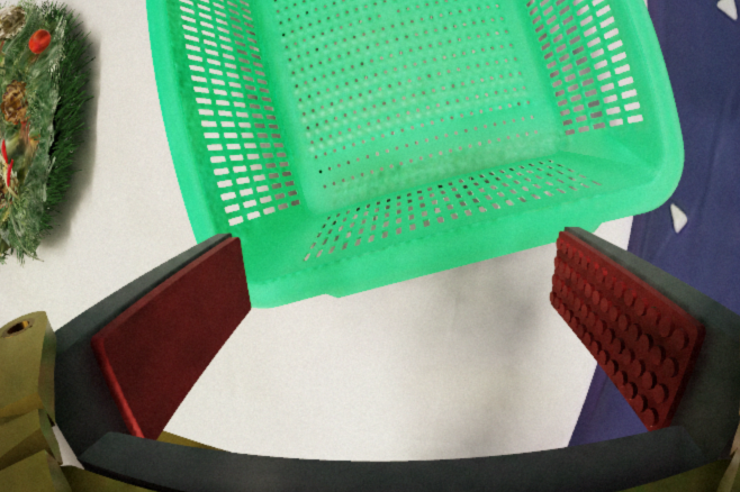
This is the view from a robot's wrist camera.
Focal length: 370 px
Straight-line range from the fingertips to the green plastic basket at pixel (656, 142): 0.159 meters.
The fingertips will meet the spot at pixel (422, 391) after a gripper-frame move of 0.017 meters right, 0.175 meters down and 0.158 meters forward.
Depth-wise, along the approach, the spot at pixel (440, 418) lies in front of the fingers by 0.155 meters.
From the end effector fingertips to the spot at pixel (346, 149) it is 0.179 meters.
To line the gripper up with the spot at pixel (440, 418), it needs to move 0.034 meters right.
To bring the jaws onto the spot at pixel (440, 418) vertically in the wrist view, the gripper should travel 0.206 meters down.
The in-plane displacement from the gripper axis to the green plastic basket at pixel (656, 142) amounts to 0.136 meters right and 0.043 meters up.
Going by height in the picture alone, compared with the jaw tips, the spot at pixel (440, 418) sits lower.
